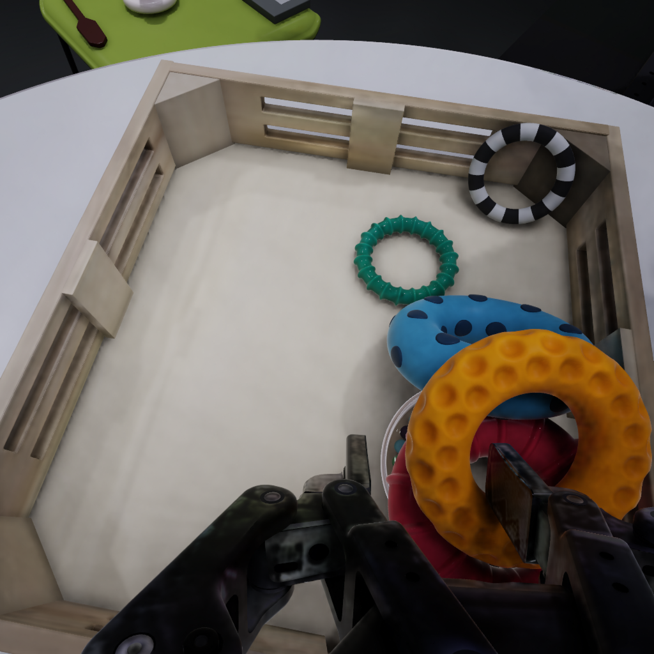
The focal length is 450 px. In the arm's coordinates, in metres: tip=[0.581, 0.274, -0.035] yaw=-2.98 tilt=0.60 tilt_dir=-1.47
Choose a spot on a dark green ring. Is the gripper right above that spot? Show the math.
Dark green ring: pixel (391, 294)
Where the gripper would land: (417, 465)
Error right in the picture ≈ -0.002 m
Error up in the picture ≈ 0.103 m
Picture right, in the arm's axes = (cos(yaw), sin(yaw)) = (cos(-2.98), sin(-2.98)) = (-0.987, -0.161)
Picture up, in the arm's axes = (-sin(yaw), cos(yaw)) = (0.161, -0.987)
Move = error right · picture right + error up · picture up = -0.002 · (-0.987, -0.161) + 0.103 · (0.161, -0.987) = (0.019, -0.101) m
Goal = tip + move = (0.581, 0.274) + (0.019, -0.101) = (0.600, 0.173) m
Length of the move = √(0.019² + (-0.101)²) = 0.103 m
Lined up (within 0.02 m)? 0.103 ≥ 0.02, so no
